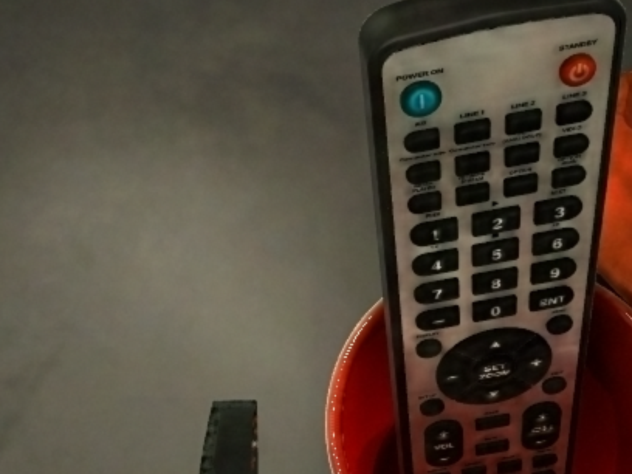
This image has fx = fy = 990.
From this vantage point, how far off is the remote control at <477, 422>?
Approximately 272 millimeters.

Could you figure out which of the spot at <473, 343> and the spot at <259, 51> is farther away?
The spot at <259, 51>.

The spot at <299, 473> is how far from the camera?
Close to 356 millimeters.

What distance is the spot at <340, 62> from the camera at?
About 424 millimeters from the camera.

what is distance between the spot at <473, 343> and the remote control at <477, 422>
35 millimeters or so.

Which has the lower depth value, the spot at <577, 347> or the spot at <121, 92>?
The spot at <577, 347>, by the look of it.

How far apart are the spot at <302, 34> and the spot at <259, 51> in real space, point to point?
I'd say 21 millimeters.

